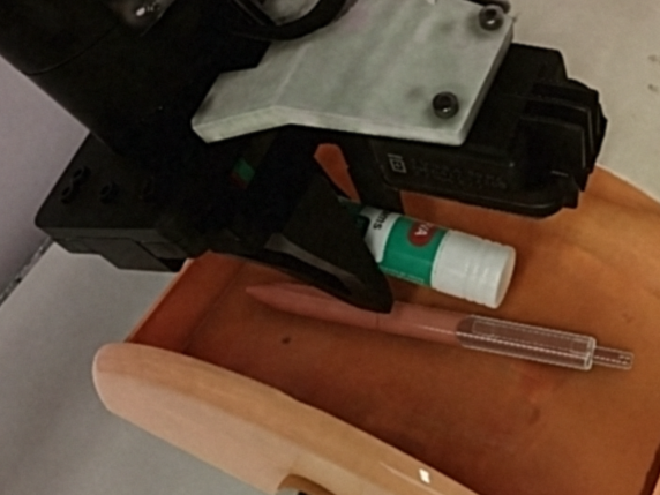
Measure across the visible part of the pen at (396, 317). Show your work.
Actual size ~ 14.7 cm
Edges: (246, 289), (632, 361)
Size in the image = sqrt((632 - 246)**2 + (361 - 289)**2) = 393 px
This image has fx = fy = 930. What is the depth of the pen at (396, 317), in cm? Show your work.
Distance = focal length * actual size / size in the image = 930 * 14.7 / 393 = 34.8 cm
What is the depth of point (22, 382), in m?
0.57
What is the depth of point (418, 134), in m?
0.20
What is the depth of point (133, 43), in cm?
21.6
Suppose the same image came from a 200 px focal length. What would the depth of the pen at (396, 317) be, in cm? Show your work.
Distance = focal length * actual size / size in the image = 200 * 14.7 / 393 = 7.5 cm
